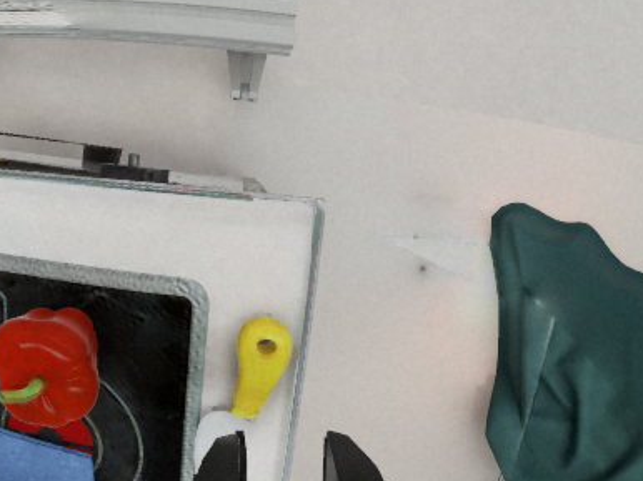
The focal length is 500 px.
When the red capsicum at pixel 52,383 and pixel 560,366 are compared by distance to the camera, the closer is the red capsicum at pixel 52,383.
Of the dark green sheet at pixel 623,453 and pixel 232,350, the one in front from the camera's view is pixel 232,350.
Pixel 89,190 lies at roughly 22 cm from the camera.
